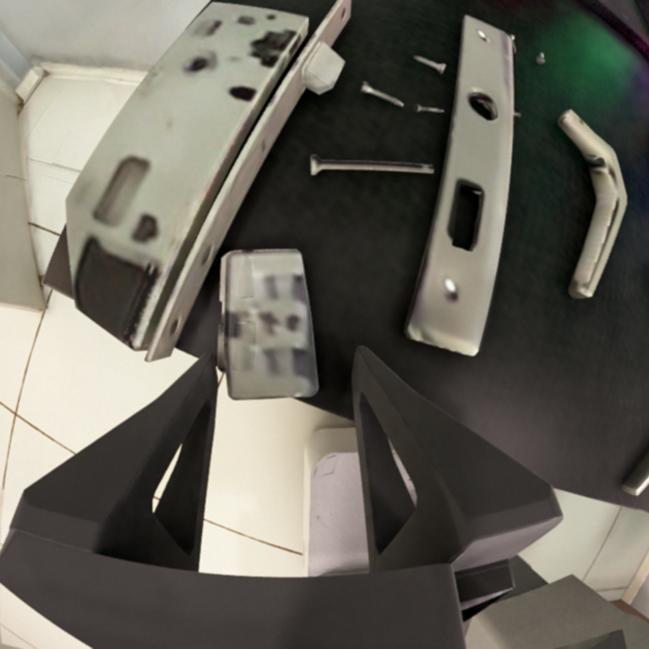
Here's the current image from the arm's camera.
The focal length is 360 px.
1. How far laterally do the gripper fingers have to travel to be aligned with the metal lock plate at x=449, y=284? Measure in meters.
right: 0.058 m
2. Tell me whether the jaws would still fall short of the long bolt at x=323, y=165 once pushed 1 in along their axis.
yes
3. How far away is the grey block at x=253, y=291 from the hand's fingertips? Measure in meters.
about 0.026 m
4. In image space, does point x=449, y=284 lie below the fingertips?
no
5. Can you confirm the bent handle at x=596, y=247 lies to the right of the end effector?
yes
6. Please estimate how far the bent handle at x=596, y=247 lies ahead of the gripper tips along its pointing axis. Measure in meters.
about 0.029 m
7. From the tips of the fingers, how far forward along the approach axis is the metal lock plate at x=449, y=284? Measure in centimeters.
about 1.7 cm
